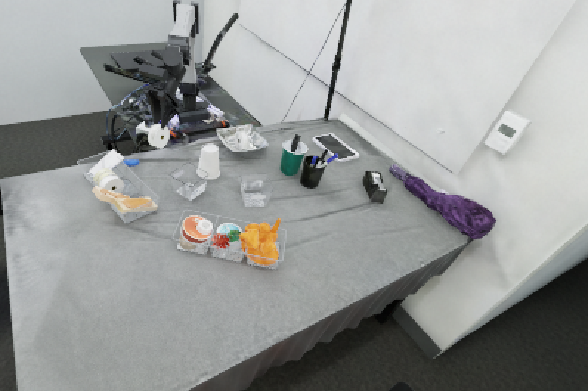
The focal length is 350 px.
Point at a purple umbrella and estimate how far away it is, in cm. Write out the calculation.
Location: (479, 226)
Edge pixels: (391, 165), (490, 231)
Size in pixels = √((490 - 391)² + (231 - 165)²) = 119 px
True size ≈ 44.1 cm
Distance = focal length × true size / size in pixels = 350 × 44.1 / 119 = 129.7 cm
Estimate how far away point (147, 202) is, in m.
1.143
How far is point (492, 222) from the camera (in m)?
1.206
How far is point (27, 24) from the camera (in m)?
2.352
